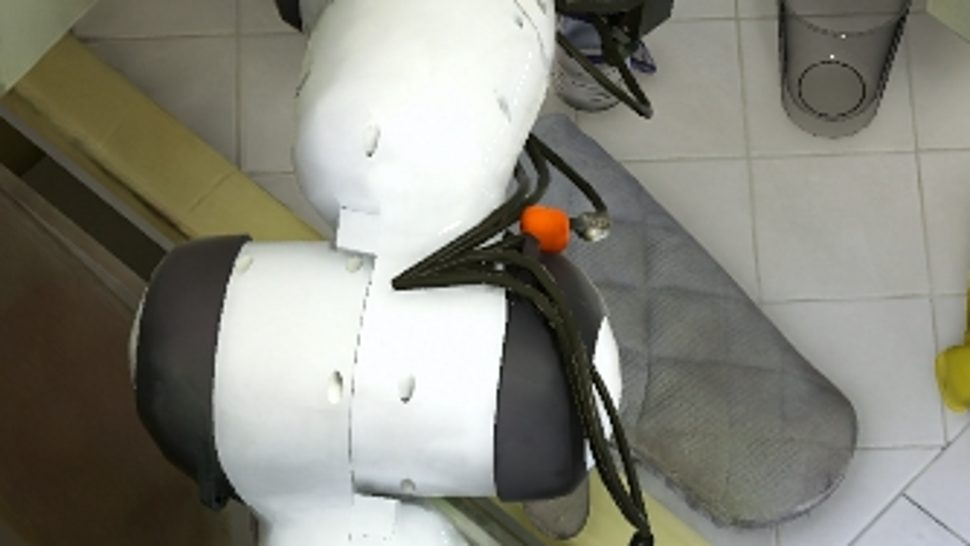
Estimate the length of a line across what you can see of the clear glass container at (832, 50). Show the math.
Physical size ≈ 7.9 cm
Edges: (778, 30), (903, 30)
Apparent size = 903 − 778 = 125 px
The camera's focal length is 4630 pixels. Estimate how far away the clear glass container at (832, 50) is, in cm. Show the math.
Depth = focal length × physical size ÷ apparent size = 4630 × 7.9 ÷ 125 = 292.6 cm
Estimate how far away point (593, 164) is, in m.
2.922
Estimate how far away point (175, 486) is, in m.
3.268
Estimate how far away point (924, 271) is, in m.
2.935
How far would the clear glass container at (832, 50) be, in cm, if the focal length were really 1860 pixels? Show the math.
Depth = focal length × physical size ÷ apparent size = 1860 × 7.9 ÷ 125 = 117.6 cm
